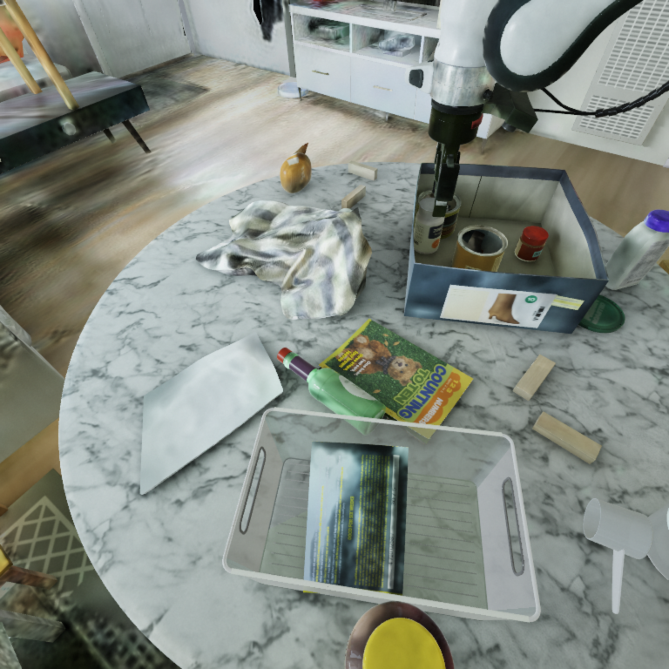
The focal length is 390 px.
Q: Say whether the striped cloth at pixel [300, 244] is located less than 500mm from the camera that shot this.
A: No.
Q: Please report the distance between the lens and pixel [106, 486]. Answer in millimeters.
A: The depth is 491mm.
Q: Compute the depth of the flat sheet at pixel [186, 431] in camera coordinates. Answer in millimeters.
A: I'd say 524mm.
